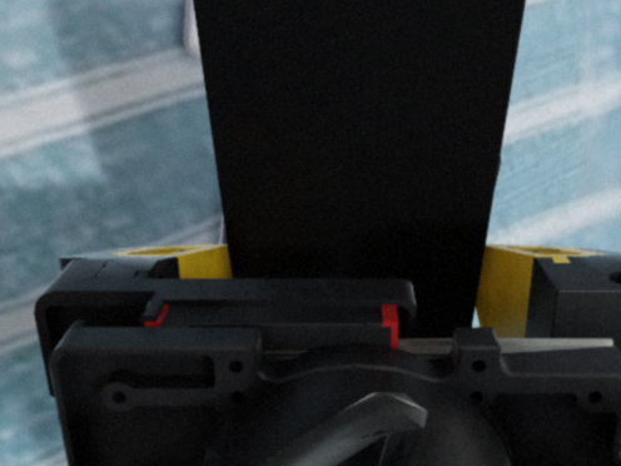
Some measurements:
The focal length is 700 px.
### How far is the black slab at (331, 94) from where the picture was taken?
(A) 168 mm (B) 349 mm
A

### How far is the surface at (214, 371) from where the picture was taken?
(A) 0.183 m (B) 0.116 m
B

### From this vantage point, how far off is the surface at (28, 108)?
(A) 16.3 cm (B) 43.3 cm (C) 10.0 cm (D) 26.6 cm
D

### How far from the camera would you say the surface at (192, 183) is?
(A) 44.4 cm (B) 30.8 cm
B

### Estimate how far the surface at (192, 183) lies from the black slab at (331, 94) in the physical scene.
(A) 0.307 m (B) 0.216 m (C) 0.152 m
C

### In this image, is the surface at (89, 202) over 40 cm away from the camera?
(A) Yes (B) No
B

